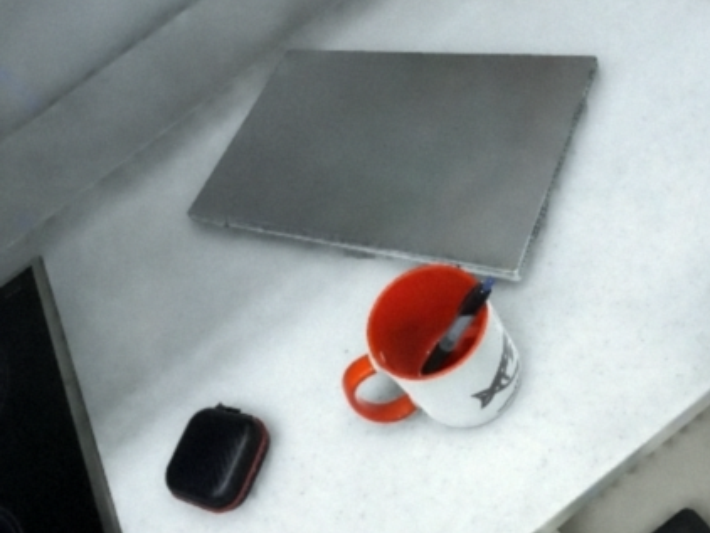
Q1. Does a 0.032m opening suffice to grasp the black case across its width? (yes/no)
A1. No.

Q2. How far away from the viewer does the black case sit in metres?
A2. 0.516m.

